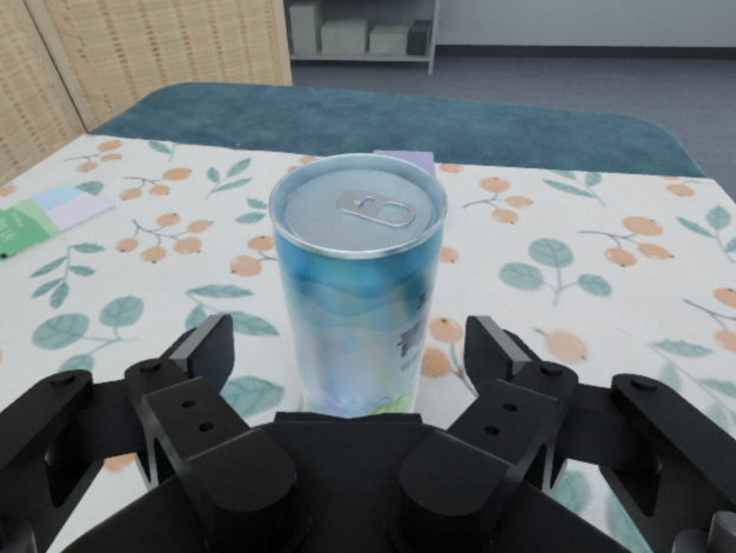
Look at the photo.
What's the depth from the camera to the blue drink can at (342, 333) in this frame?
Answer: 125 mm.
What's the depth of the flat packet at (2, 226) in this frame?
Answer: 339 mm.
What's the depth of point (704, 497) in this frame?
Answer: 71 mm.
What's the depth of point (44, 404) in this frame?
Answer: 82 mm.
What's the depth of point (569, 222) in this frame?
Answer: 354 mm.
